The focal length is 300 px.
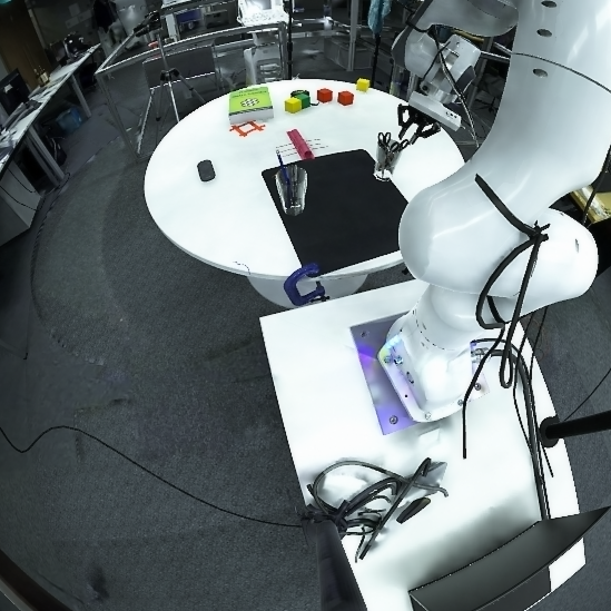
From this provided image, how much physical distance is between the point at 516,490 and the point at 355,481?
0.368 metres

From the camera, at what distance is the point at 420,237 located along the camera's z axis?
0.251m

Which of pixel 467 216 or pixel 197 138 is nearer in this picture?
pixel 467 216

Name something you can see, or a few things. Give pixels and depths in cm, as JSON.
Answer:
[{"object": "glass", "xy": [382, 168], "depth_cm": 81.5}, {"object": "green book", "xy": [245, 105], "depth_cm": 102.8}, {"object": "open laptop", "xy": [514, 569], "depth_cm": 25.6}]

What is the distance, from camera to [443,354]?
17.27 inches

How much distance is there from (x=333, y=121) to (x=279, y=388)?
3.264 ft

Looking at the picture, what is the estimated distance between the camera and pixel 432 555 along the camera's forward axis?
412mm

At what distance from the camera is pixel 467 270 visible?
244 millimetres

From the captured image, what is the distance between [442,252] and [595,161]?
16.5 cm

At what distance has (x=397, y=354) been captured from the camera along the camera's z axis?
53.2cm

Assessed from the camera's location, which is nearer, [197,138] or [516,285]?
[516,285]

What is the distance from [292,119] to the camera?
1033 mm

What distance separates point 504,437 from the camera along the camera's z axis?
19.91 inches

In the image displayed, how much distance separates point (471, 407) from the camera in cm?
54.2

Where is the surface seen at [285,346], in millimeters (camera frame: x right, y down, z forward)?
(-41, 85, 617)

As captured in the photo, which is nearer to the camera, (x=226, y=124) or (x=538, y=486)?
(x=538, y=486)

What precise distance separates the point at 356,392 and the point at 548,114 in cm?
53.8

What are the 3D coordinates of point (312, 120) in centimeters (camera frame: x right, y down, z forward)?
(2.5, -71.9, 102.7)
